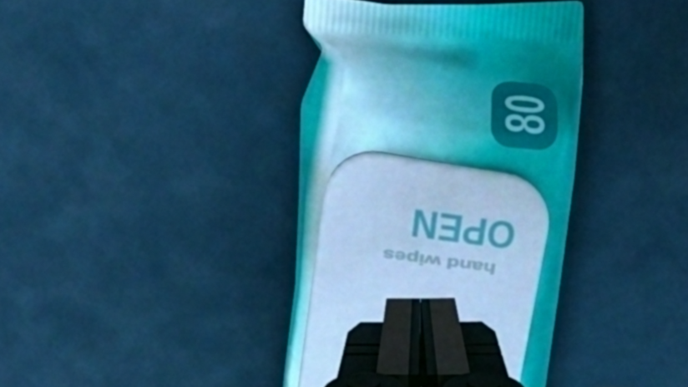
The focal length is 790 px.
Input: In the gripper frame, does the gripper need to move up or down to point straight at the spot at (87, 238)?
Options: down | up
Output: down
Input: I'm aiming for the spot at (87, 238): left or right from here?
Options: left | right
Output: left
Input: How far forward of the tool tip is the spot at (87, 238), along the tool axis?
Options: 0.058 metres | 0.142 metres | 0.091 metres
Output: 0.142 metres
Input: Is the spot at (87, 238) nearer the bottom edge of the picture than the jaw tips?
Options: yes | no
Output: no
